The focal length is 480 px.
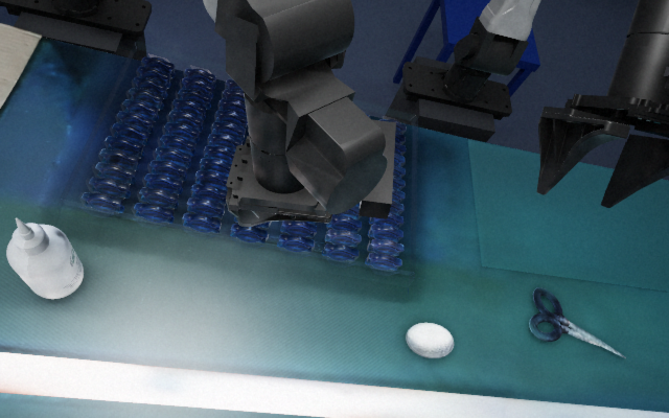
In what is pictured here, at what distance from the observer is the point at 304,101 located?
325mm

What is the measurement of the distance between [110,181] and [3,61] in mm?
259

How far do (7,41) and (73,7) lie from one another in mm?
99

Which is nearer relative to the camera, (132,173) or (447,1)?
(132,173)

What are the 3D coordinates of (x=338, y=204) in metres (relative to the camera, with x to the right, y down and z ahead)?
(0.003, -0.003, 0.345)

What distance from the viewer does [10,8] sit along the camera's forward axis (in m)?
0.696

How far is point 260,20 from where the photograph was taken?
0.283 meters

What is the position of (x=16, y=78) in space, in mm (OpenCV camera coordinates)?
(-424, -174, 640)

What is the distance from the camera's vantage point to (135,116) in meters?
0.620

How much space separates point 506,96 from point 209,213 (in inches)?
22.33

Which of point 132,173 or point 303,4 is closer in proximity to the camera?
point 303,4

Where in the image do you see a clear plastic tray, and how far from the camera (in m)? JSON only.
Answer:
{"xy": [75, 164], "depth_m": 0.582}

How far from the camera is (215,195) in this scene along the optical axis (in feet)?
1.985

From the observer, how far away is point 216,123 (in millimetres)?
653

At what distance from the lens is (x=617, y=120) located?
0.436 m

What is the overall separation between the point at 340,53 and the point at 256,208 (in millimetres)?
168

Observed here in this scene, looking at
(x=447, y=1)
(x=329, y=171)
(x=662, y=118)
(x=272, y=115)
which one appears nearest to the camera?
(x=329, y=171)

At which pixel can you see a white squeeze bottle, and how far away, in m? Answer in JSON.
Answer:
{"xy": [49, 273], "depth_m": 0.462}

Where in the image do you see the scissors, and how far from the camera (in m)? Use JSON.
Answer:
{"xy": [541, 317], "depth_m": 0.665}

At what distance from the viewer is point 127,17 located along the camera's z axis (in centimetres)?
72.6
